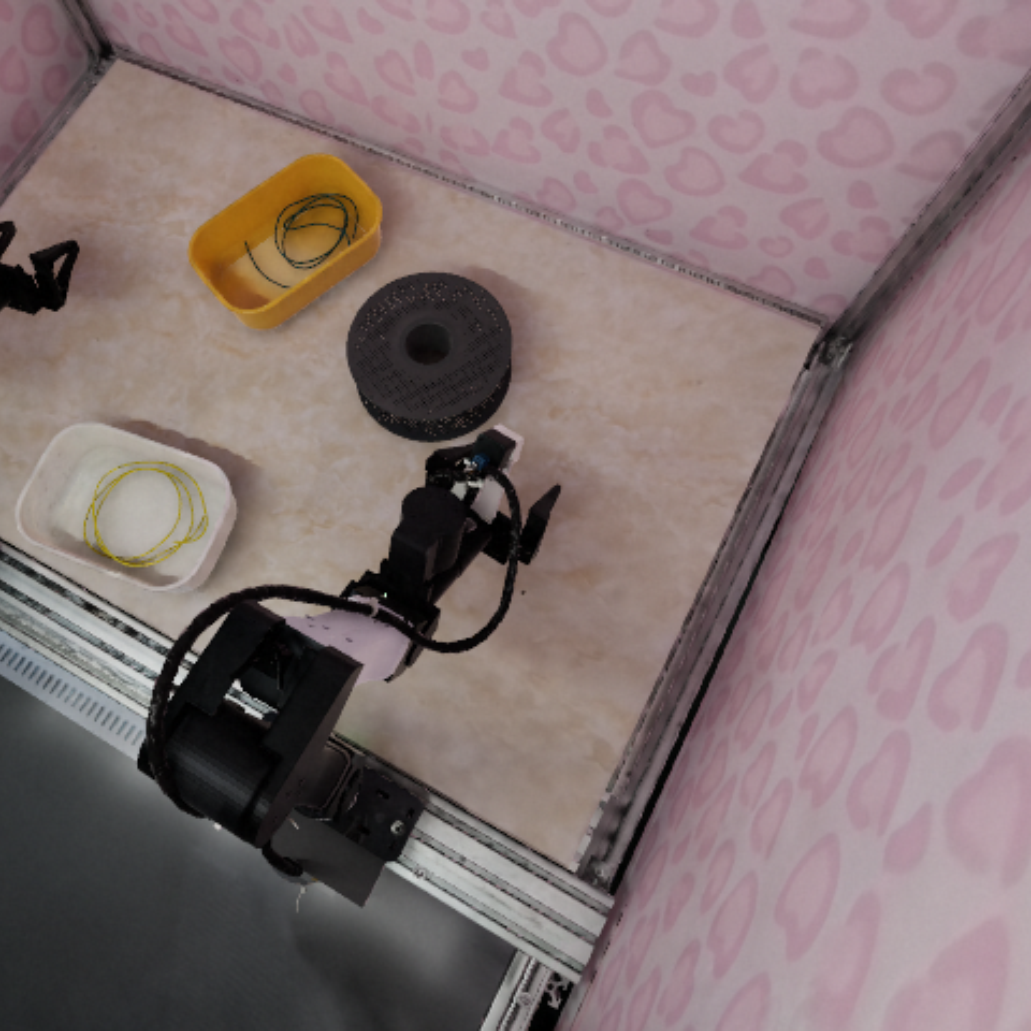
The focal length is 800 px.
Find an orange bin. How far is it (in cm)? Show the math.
Location: (230, 286)
Edges: (213, 294), (366, 184)
Size in pixels = sqrt((366 - 213)^2 + (294 - 184)^2) = 188 px
True size: about 24.9 cm
Distance = focal length * true size / size in pixels = 800 * 24.9 / 188 = 106.0 cm
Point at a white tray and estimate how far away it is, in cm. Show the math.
Location: (93, 445)
Edges: (34, 470), (225, 543)
Size in pixels = sqrt((225 - 34)^2 + (543 - 470)^2) = 204 px
True size: about 24.9 cm
Distance = focal length * true size / size in pixels = 800 * 24.9 / 204 = 97.6 cm
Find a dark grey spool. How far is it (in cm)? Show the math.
Location: (449, 318)
Edges: (428, 273), (428, 441)
Size in pixels = 441 - 273 = 168 px
True size: about 20.7 cm
Distance = focal length * true size / size in pixels = 800 * 20.7 / 168 = 98.6 cm
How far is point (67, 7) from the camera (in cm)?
121.2
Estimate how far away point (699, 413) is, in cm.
97.0
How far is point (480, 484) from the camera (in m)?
0.733
